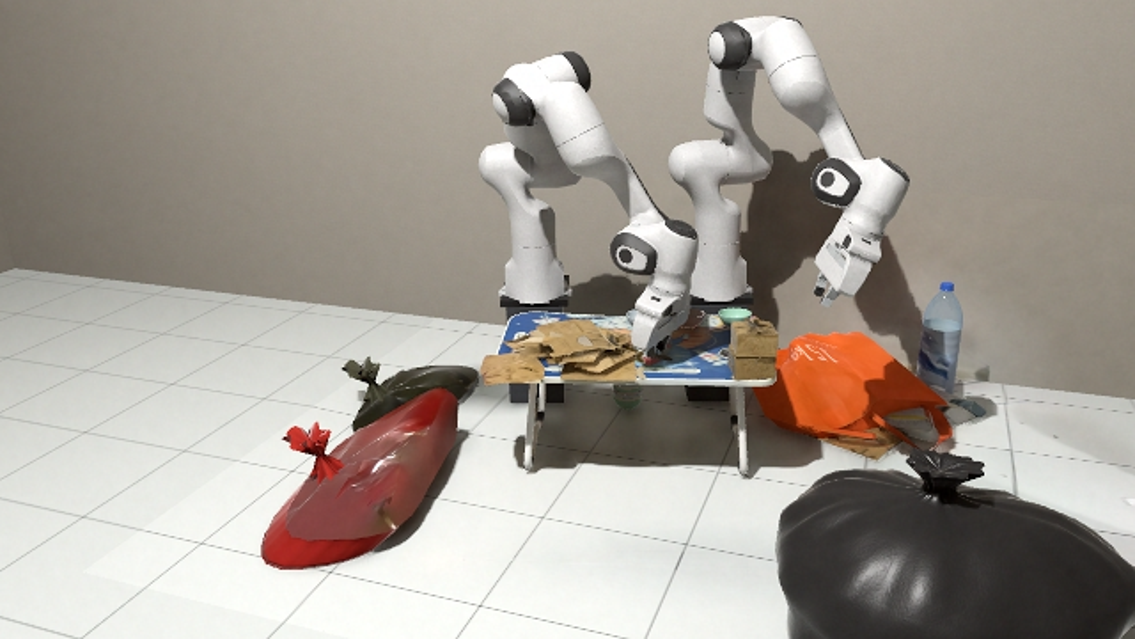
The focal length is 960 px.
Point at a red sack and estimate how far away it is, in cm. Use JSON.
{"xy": [376, 460], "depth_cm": 198.8}
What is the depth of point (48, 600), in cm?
173.8
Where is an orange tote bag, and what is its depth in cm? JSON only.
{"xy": [862, 377], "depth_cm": 233.5}
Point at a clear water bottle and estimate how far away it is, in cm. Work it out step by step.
Pixel: (935, 359)
Endpoints: (934, 386), (946, 291)
Span in pixels = sqrt((946 - 934)^2 + (386 - 291)^2) = 96 px
Actual span ≈ 24.3 cm
Distance = focal length * actual span / span in pixels = 960 * 24.3 / 96 = 243.0 cm
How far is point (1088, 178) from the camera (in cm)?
231.1
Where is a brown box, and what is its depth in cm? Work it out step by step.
Pixel: (740, 364)
Endpoints: (729, 361), (776, 366)
Span in pixels = sqrt((776 - 729)^2 + (366 - 361)^2) = 47 px
Actual span ≈ 9.6 cm
Distance = focal length * actual span / span in pixels = 960 * 9.6 / 47 = 196.1 cm
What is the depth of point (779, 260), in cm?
264.1
